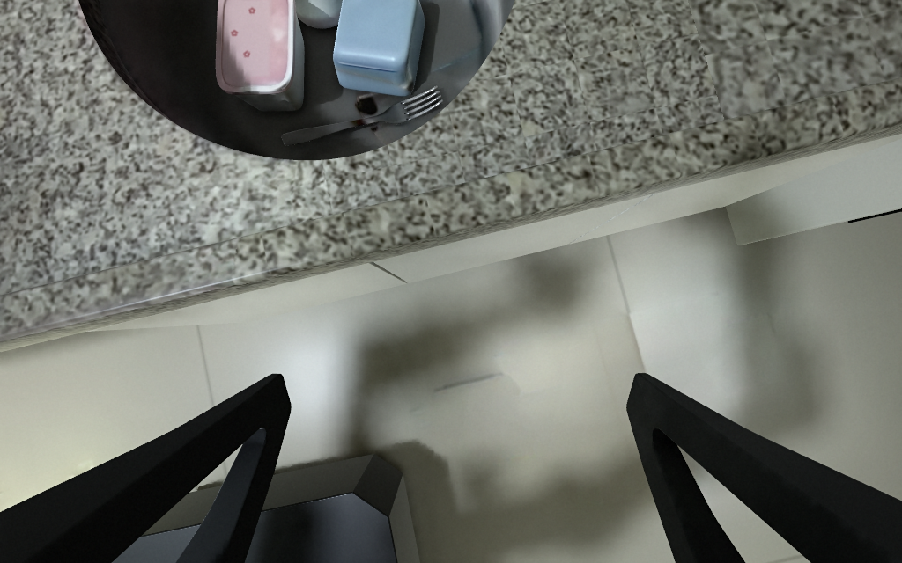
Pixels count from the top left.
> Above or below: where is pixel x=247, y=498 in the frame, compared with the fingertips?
Below
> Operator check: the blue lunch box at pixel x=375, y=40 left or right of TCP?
Left
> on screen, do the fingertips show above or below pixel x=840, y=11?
Below
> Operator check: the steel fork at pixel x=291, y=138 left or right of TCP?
Left
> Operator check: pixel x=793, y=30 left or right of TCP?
Right
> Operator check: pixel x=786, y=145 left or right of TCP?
Right
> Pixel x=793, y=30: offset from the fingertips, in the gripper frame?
22.6 centimetres right, 10.4 centimetres up and 23.0 centimetres forward
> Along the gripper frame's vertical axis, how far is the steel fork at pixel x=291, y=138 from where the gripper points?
2.0 centimetres up
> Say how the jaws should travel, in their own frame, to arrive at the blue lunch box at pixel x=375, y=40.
8.0 centimetres left, 10.6 centimetres up and 36.6 centimetres forward
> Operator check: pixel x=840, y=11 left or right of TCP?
Right
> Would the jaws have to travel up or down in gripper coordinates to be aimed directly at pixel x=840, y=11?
Up
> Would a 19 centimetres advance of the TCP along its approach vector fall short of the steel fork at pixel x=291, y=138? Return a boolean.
True
